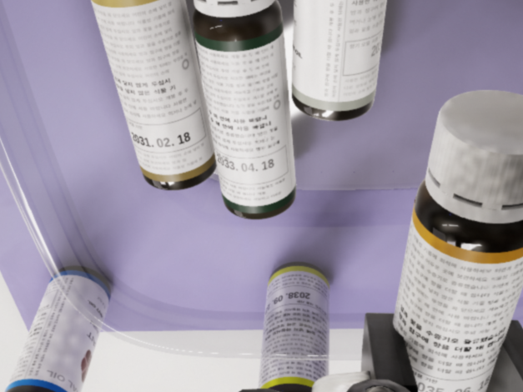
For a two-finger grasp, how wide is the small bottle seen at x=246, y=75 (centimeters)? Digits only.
2.3
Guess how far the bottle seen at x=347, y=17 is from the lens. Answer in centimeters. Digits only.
17.8
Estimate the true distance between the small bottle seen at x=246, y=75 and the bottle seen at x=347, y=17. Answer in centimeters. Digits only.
3.0
